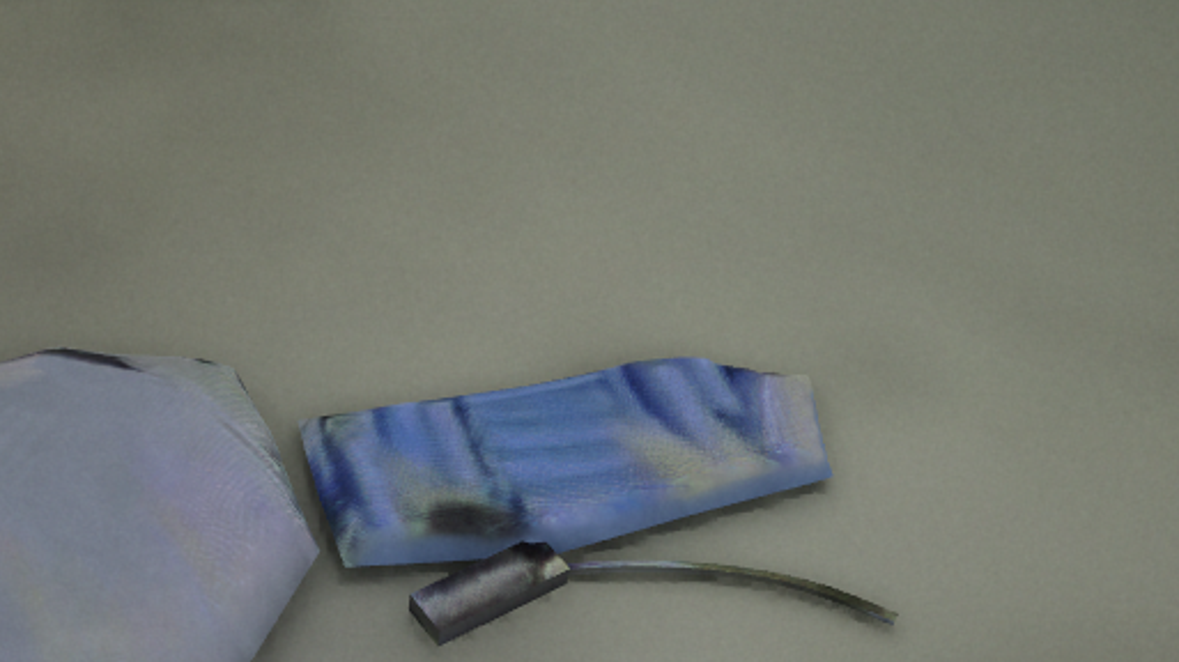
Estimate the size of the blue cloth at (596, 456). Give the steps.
True size: about 21.8 cm
Edge pixels: (322, 505), (817, 418)
Apparent size = sqrt((817 - 322)^2 + (505 - 418)^2) = 503 px
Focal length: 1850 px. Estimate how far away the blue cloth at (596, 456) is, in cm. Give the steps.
Depth = focal length * true size / apparent size = 1850 * 21.8 / 503 = 80.2 cm
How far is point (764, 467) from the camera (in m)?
0.777
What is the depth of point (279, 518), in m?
0.705
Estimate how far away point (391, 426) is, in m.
0.767
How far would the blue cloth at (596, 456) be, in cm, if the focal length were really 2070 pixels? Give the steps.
Depth = focal length * true size / apparent size = 2070 * 21.8 / 503 = 89.7 cm
